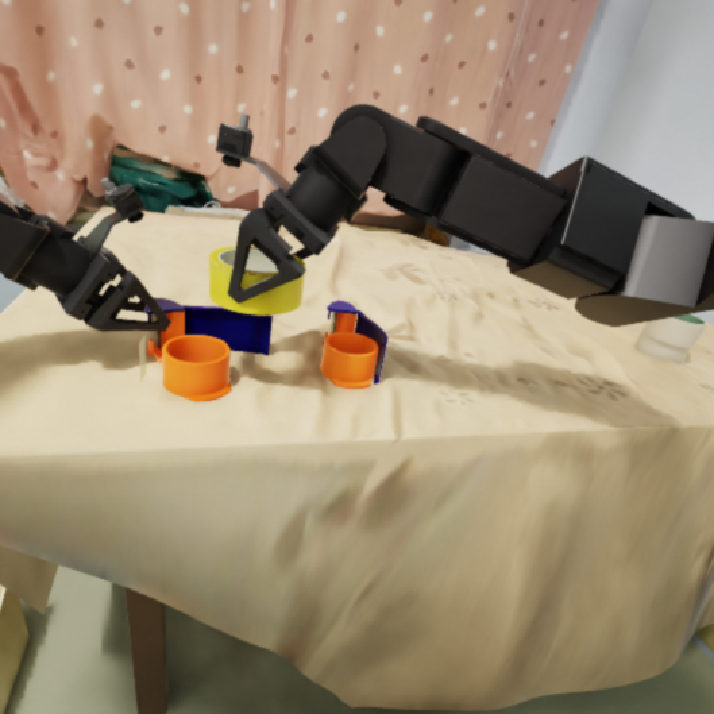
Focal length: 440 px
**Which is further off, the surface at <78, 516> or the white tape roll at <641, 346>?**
white tape roll at <641, 346>

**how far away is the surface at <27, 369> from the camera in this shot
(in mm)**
459

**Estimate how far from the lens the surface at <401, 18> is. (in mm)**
1119

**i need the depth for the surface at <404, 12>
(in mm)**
1114

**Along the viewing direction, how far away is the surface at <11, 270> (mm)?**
392

